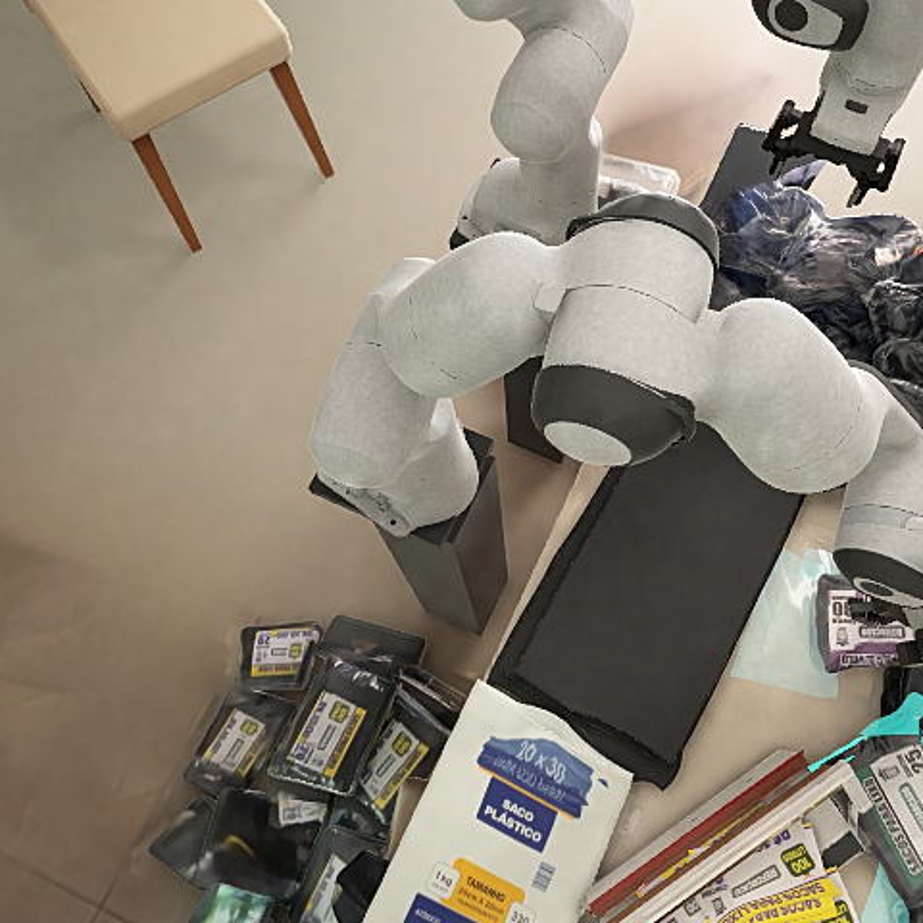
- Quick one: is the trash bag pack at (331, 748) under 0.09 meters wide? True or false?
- False
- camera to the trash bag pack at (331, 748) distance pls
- Roughly 1.67 meters
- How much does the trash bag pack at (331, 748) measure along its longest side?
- Roughly 0.23 meters
